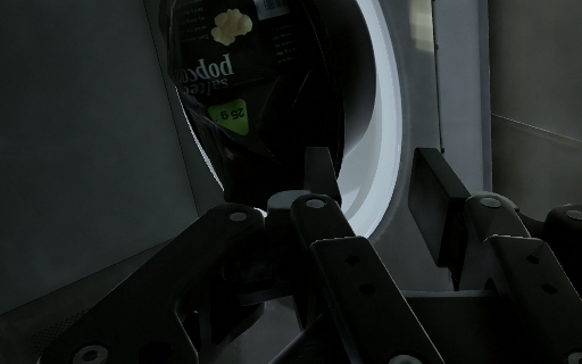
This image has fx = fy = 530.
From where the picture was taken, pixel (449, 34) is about 26 cm away.
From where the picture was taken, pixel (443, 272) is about 30 cm away.
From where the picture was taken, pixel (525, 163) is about 30 cm away.
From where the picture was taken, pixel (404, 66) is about 27 cm away.
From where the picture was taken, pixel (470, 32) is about 27 cm away.
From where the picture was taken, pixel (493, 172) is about 32 cm away.
